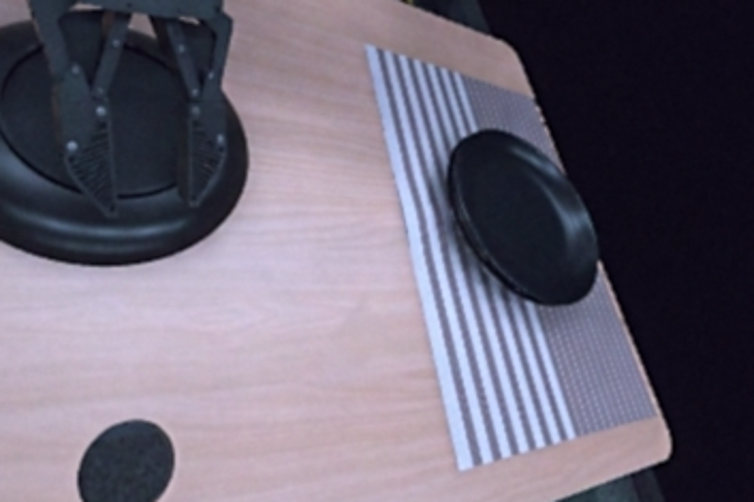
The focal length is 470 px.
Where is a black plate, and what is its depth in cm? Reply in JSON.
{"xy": [524, 186], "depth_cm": 55.4}
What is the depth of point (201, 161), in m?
0.31
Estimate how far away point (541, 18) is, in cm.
155.6
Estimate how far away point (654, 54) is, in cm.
127.6
